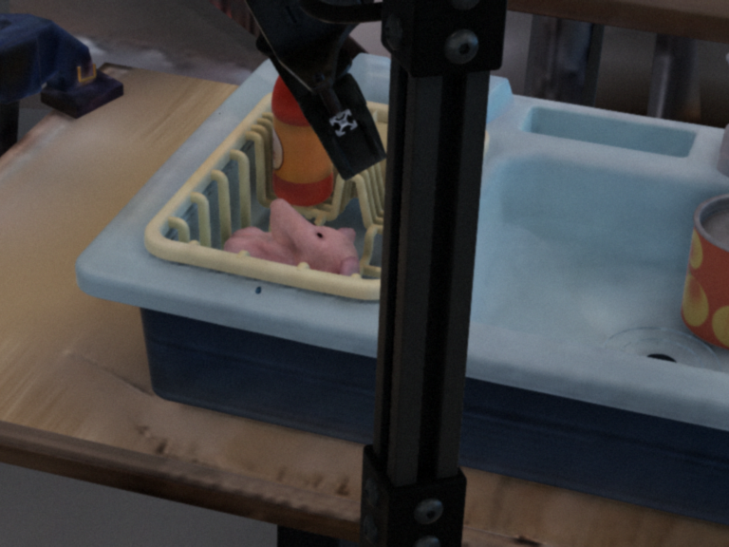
- How far back from the lens is the yellow dish rack at (357,186) (m)? No need to be exact.
- ~0.80 m.
- Give the depth of pixel (286,111) relative to the camera. Give it in m. No need to be exact.
- ~0.79 m.
- Looking at this photo, would you say pixel (479,406) is nearer to the camera than the blue clamp at (4,73)?
- Yes.
- How far does pixel (363,435) lie from the point of view of this shot (m)? No need to be exact.
- ~0.73 m.
- How far is pixel (552,375) from where the picture was taken (m)? No need to be exact.
- ~0.65 m.
- How far is pixel (686,125) from where the picture was taken (m)? No need to be exact.
- ~0.85 m.
- Compute the depth of pixel (607,321) in camera coordinates. Give it in m. No need to be exact.
- ~0.78 m.
- what depth is pixel (448,67) at
Give it in m. No need to be exact.
- ~0.37 m.
